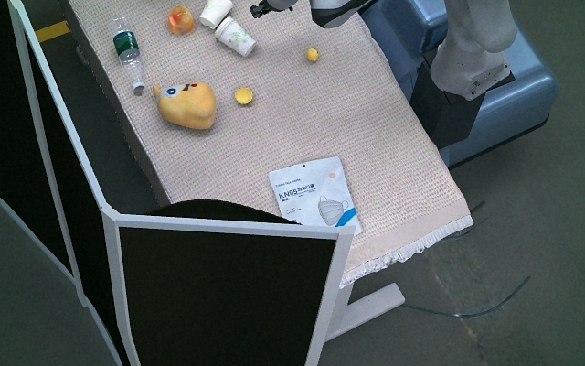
sensor-to-white cups near (239, 37) distance: 3.9 m
the clear plastic bottle near (119, 32) farther than the point at (58, 117) by: 0.9 m
the yellow plush toy near (171, 104) z-depth: 3.7 m
the point at (343, 57) distance from viewpoint: 3.9 m
distance from camera to the point at (64, 180): 3.3 m
lens-to-point at (205, 281) distance: 3.0 m
distance from camera to the point at (249, 146): 3.8 m
Euclidean distance the white cups near (239, 37) to the yellow plush toy near (171, 104): 0.3 m
